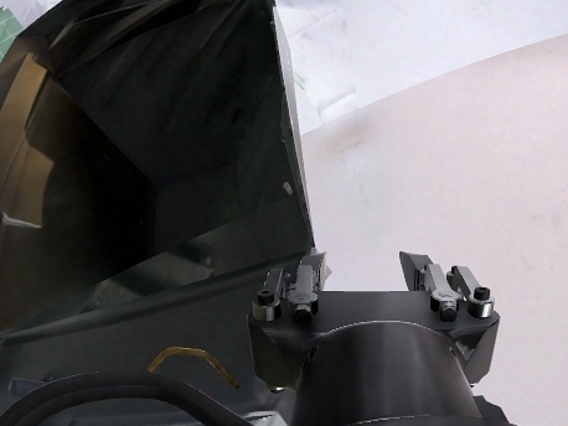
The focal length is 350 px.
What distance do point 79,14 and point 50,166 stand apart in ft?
1.03

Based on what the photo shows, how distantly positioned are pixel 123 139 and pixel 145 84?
14.5 centimetres

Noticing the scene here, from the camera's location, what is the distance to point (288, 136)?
0.46m

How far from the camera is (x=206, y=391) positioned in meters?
0.22

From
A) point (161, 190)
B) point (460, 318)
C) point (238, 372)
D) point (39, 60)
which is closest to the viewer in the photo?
point (460, 318)

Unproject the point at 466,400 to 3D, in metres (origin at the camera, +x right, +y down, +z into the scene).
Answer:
(0.036, 0.039, 0.056)

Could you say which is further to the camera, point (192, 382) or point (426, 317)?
point (192, 382)

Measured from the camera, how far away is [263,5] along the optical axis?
0.55 metres

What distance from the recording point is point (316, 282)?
6.80 inches

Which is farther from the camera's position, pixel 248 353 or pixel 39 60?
pixel 39 60

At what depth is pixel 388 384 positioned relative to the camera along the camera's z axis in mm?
59

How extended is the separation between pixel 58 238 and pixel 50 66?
0.35 metres

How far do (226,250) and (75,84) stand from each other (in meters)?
0.50

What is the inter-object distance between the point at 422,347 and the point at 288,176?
45.4cm

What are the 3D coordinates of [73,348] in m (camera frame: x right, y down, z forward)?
(-0.224, 0.132, 0.296)

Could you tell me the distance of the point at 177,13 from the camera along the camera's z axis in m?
0.52

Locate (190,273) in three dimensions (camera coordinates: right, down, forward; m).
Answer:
(-0.119, 0.073, 0.420)

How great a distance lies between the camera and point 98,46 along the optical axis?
0.55 meters

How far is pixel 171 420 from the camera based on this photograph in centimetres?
21.2

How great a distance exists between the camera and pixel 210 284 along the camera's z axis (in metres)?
0.30

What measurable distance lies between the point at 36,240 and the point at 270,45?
53.7cm

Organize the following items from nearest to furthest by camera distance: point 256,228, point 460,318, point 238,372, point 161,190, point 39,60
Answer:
point 460,318 < point 238,372 < point 256,228 < point 39,60 < point 161,190

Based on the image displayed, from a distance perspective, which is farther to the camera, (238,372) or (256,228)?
(256,228)
